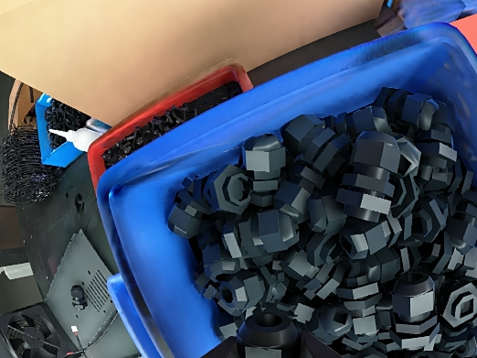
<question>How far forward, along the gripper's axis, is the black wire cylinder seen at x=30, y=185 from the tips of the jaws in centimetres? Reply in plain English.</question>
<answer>16.9 cm more.</answer>
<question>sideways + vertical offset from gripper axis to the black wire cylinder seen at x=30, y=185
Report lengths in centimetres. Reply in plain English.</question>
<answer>That's 34.0 cm left and 4.0 cm up.</answer>
